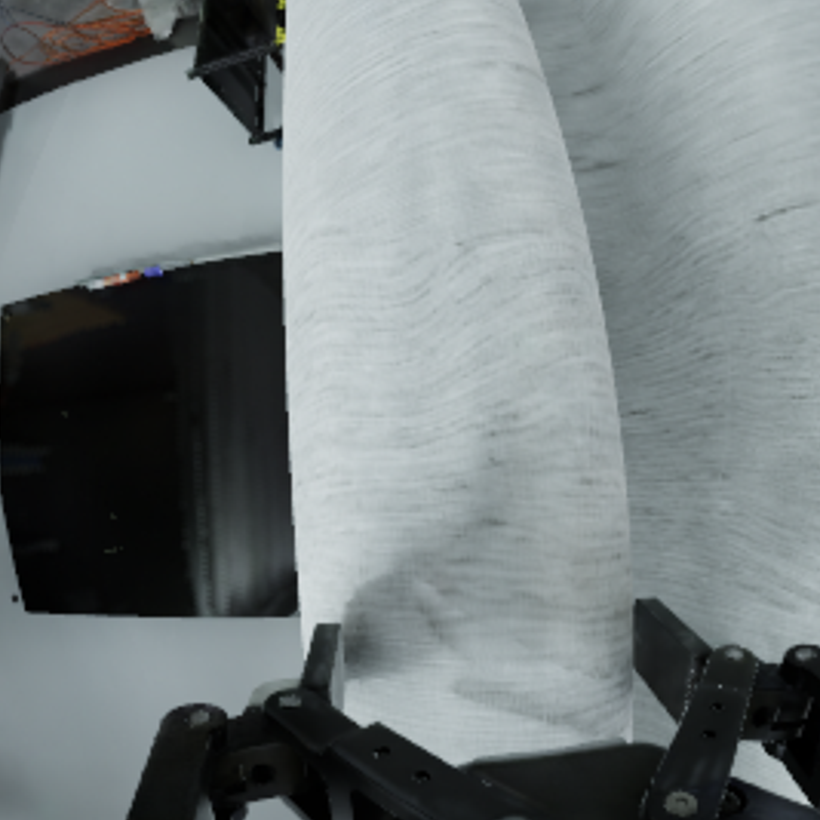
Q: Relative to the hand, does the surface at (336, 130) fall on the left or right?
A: I'm going with left.
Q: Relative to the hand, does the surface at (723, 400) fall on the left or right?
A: I'm going with right.
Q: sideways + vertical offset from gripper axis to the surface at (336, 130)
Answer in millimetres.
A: You'd move 45 millimetres left and 151 millimetres up.
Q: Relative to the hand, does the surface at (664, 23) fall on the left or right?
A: I'm going with right.
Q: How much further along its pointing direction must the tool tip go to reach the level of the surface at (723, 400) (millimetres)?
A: 21 millimetres along the approach axis.
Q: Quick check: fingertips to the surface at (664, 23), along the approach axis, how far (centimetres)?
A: Close to 3.5 centimetres.
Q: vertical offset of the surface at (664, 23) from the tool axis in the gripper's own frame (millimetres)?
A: You'd move 226 millimetres up.
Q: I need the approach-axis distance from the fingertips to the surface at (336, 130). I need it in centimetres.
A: Roughly 1.4 centimetres.
